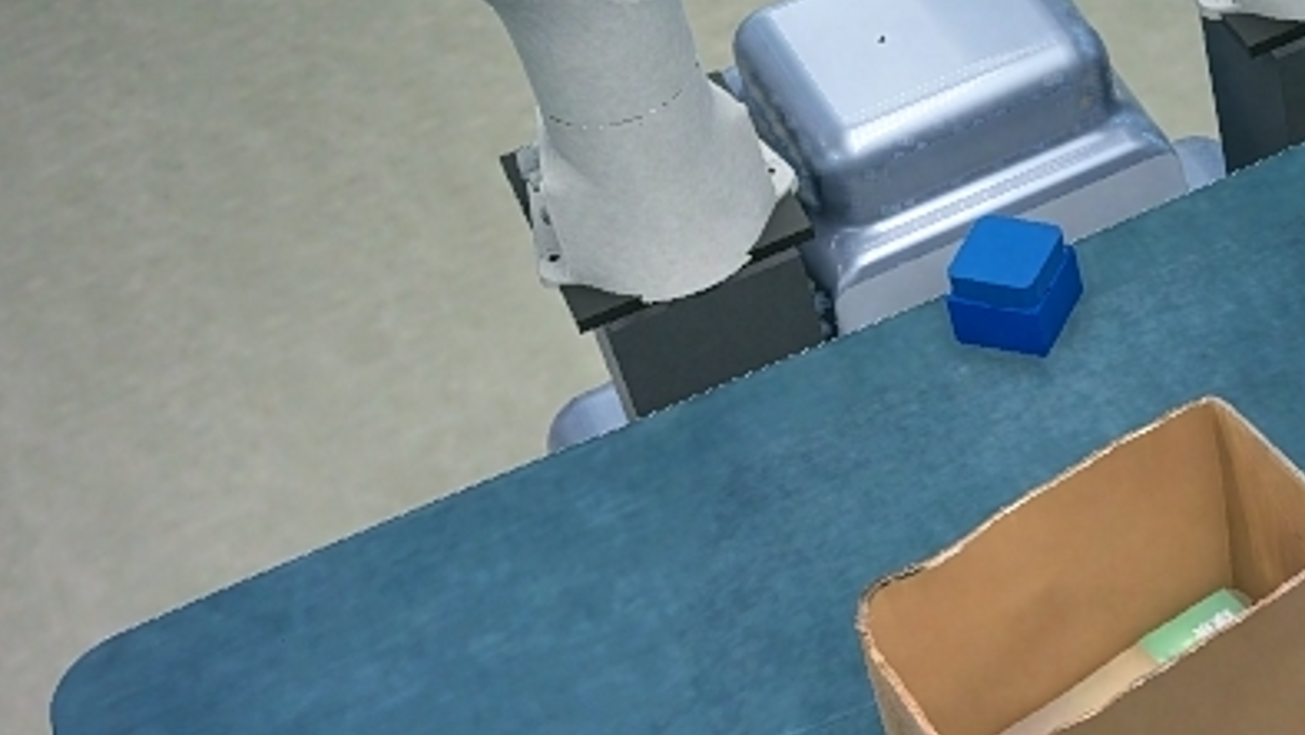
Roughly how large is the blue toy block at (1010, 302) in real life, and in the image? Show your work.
Actual size ≈ 8.5 cm
Opposite edges: (1002, 350), (1025, 219)
Size in pixels = √((1025 − 1002)² + (350 − 219)²) = 133 px
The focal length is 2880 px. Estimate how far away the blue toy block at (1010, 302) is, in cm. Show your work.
Depth = focal length × actual size ÷ size in pixels = 2880 × 8.5 ÷ 133 = 184.1 cm
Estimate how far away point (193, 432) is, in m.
3.067
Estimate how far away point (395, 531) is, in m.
1.814
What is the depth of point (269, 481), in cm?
298.9
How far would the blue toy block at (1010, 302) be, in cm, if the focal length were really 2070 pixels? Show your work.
Depth = focal length × actual size ÷ size in pixels = 2070 × 8.5 ÷ 133 = 132.3 cm
